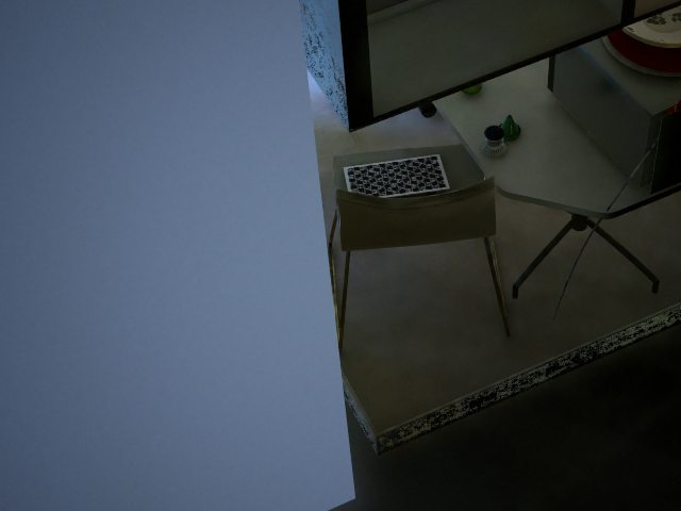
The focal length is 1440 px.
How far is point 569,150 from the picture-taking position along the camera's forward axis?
410.3 cm

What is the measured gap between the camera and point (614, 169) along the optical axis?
404.7cm

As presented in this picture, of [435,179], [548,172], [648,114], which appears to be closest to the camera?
[648,114]

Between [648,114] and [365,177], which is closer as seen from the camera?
[648,114]

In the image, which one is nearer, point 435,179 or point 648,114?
point 648,114

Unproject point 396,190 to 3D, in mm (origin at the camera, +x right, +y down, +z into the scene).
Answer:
(167, -196, 4307)

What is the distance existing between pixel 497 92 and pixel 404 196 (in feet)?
1.382

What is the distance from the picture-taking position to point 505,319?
4.537 meters

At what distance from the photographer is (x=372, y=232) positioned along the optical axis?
4.117 meters

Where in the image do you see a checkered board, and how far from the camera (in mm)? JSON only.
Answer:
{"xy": [412, 179], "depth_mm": 4346}

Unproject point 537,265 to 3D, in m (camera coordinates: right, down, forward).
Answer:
(0.641, 0.033, 4.673)

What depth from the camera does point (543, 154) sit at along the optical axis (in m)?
4.099

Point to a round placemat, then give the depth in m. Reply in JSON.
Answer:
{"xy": [629, 62], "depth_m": 3.870}

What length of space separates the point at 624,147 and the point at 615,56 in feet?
0.823

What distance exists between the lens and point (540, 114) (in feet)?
13.777

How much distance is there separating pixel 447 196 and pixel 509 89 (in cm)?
50.5

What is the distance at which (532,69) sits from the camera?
4.317 m

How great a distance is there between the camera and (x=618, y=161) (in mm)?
4014

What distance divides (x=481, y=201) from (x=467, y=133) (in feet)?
0.782

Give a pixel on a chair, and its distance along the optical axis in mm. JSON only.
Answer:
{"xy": [470, 220], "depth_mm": 4130}
